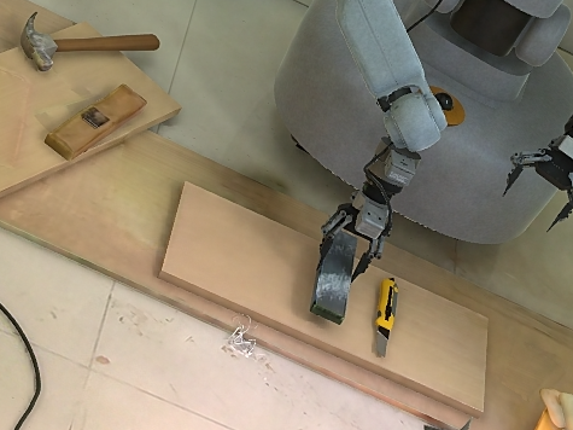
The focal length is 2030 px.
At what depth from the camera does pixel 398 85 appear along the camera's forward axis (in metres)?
3.344

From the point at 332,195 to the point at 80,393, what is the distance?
32.45 inches

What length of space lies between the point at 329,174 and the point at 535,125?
0.396 metres

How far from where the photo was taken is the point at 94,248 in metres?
3.308

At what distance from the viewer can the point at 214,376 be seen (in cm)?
323.1

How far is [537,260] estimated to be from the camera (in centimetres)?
387.7

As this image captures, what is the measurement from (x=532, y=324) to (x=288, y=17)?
2.794ft

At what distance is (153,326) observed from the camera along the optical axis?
128.06 inches

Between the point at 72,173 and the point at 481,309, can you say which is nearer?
the point at 72,173

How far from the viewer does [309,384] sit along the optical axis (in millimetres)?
3318

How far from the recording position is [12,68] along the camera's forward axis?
3.524m

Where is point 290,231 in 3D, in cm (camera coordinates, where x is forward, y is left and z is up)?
(354.1, -0.6, -2.8)

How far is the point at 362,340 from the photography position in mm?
3412

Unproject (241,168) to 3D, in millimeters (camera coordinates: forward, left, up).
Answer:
(3665, 80, 84)

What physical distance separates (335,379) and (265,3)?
1.035 metres

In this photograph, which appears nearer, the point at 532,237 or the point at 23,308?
the point at 23,308

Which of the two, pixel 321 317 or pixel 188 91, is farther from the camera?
pixel 188 91
